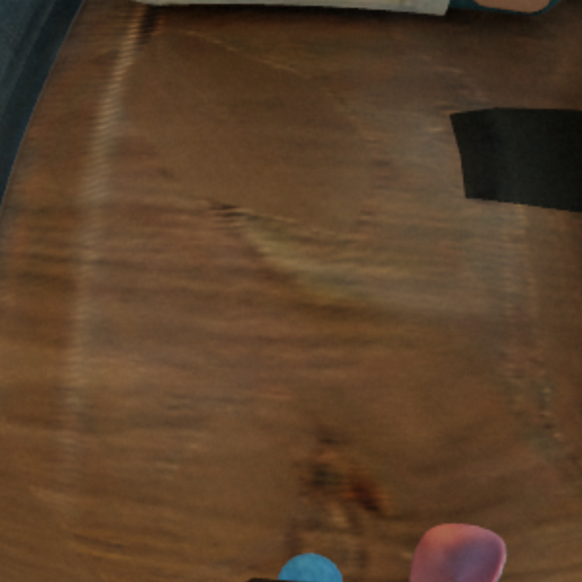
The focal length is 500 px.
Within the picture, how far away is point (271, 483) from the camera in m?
0.144

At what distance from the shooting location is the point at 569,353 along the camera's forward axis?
0.149 metres

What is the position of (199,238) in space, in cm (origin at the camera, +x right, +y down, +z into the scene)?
(-3.2, -1.8, 16.8)

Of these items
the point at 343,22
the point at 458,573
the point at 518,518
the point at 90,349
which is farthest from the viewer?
the point at 343,22

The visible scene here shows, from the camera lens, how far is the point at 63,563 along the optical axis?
139 mm

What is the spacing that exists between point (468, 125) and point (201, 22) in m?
0.126

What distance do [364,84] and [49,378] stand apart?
0.530ft

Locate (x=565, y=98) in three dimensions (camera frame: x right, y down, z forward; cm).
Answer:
(11.7, -8.3, 17.8)

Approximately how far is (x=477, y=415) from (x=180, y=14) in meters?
0.209

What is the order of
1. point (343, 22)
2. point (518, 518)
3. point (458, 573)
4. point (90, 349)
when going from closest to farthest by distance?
point (458, 573), point (518, 518), point (90, 349), point (343, 22)

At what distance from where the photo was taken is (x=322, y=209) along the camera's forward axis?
169mm

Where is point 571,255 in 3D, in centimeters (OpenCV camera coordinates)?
(10.1, -1.3, 15.9)

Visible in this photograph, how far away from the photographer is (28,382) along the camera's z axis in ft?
0.515

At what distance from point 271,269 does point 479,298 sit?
0.070 meters

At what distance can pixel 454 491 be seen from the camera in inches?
5.49

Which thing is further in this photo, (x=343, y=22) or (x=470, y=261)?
(x=343, y=22)

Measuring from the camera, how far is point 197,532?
5.54 inches

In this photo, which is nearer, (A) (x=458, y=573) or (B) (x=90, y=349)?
(A) (x=458, y=573)

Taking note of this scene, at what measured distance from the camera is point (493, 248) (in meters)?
0.161

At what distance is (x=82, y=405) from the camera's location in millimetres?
154

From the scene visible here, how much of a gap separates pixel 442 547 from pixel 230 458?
0.072 metres

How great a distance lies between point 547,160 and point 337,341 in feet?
0.357
